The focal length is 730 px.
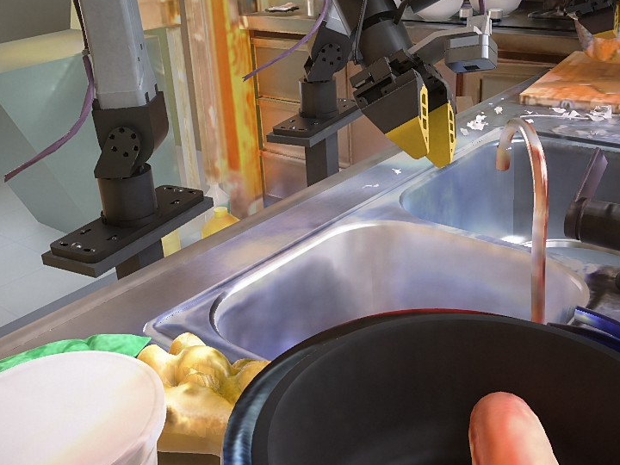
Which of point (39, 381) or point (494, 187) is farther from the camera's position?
point (494, 187)

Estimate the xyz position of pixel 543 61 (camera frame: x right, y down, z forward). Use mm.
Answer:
(604, -441, 1882)

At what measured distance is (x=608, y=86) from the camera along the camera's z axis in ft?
4.214

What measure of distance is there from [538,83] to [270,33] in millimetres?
1313

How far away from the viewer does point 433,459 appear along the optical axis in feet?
1.538

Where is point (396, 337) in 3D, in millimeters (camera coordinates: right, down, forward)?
(55, 67, 461)

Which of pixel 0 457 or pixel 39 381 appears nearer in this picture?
pixel 0 457

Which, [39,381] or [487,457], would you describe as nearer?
[487,457]

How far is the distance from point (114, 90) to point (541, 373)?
530 millimetres

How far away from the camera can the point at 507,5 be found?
80.28 inches

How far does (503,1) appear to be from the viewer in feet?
6.648

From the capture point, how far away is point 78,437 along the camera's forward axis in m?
0.404

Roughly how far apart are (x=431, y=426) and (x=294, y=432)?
0.112 metres

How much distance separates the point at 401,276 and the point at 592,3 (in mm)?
607

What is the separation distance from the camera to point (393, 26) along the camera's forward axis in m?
0.713

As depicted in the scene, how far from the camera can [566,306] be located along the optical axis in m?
0.729

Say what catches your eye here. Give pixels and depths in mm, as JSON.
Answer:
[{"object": "dark faucet lever", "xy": [578, 206], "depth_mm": 691}]

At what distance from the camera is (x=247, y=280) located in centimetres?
75.2
